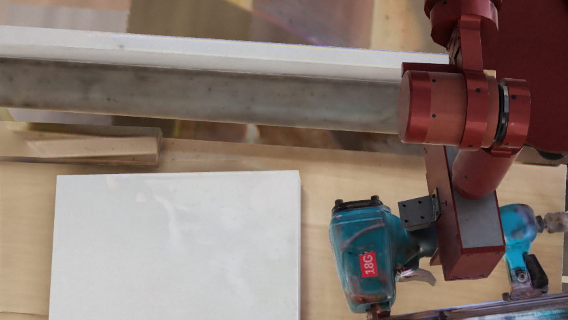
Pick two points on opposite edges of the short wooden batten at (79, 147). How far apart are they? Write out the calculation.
True size ≈ 4.4 cm
Opposite edges: (79, 164), (81, 124)
Size in pixels = √((81 − 79)² + (164 − 124)²) = 40 px
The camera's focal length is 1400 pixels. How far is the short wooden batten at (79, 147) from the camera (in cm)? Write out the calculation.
Depth = focal length × true size ÷ size in pixels = 1400 × 4.4 ÷ 40 = 154.0 cm
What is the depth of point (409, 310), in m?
1.47
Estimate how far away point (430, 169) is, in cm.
135.4
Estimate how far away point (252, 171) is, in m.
1.49
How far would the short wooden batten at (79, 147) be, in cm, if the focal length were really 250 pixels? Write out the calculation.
Depth = focal length × true size ÷ size in pixels = 250 × 4.4 ÷ 40 = 27.5 cm
